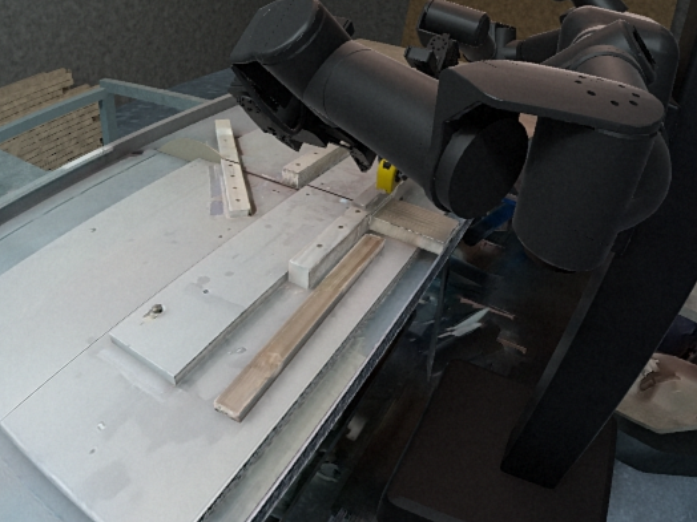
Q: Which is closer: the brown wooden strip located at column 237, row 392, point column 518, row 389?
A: the brown wooden strip located at column 237, row 392
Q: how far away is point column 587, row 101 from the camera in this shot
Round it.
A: 25 centimetres
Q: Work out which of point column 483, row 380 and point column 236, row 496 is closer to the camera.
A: point column 236, row 496
